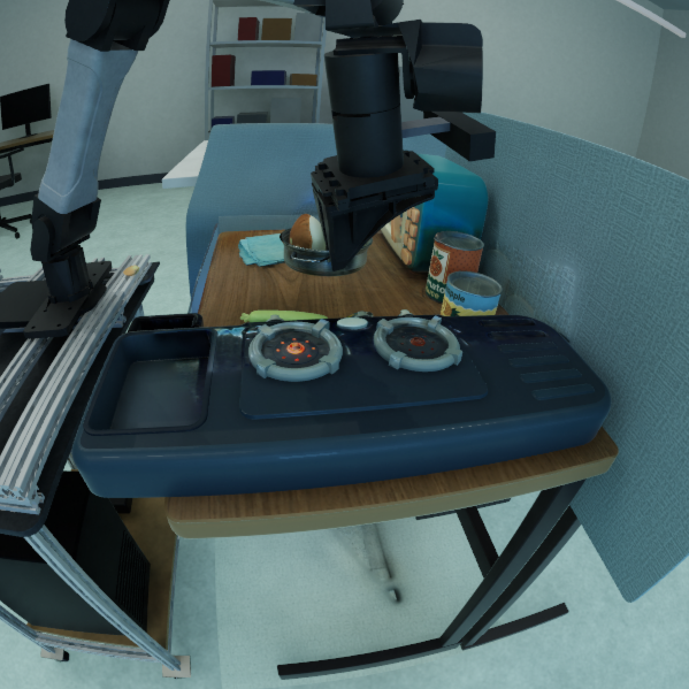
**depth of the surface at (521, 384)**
34.8 cm

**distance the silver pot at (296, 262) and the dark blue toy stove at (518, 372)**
24.0 cm

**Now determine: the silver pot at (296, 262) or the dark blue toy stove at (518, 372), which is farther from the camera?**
the silver pot

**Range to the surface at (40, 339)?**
43.8 cm

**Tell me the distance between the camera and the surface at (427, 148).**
93.9 cm

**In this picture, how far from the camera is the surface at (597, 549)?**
36.8 cm

